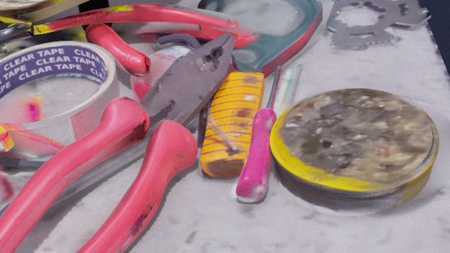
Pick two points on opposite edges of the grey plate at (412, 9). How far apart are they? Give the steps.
Actual size ≈ 7.8 cm
Opposite edges: (328, 17), (428, 11)
Size in pixels = √((428 - 328)² + (17 - 11)²) = 100 px
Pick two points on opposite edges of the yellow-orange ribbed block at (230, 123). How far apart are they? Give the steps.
Actual size ≈ 2.9 cm
Opposite edges: (208, 119), (252, 128)
Size in pixels = √((252 - 208)² + (128 - 119)²) = 45 px
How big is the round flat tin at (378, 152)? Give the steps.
Actual size ≈ 9.4 cm
Opposite edges: (270, 152), (438, 152)
Size in pixels = 438 - 270 = 168 px
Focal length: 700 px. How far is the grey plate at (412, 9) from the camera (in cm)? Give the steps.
Distance from the camera = focal length · actual size / size in pixels = 700 · 7.8 / 100 = 54.6 cm
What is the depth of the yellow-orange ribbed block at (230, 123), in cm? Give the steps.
Distance from the camera = focal length · actual size / size in pixels = 700 · 2.9 / 45 = 45.1 cm
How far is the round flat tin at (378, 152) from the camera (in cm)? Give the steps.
Distance from the camera = focal length · actual size / size in pixels = 700 · 9.4 / 168 = 39.2 cm
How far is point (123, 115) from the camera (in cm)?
40.4
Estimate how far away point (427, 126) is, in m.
0.41
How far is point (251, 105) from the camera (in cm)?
45.1
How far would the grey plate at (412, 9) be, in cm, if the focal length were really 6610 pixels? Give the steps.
Distance from the camera = focal length · actual size / size in pixels = 6610 · 7.8 / 100 = 515.6 cm
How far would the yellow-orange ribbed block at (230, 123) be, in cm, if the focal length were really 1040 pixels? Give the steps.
Distance from the camera = focal length · actual size / size in pixels = 1040 · 2.9 / 45 = 67.0 cm
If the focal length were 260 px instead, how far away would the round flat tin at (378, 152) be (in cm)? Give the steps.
Distance from the camera = focal length · actual size / size in pixels = 260 · 9.4 / 168 = 14.5 cm
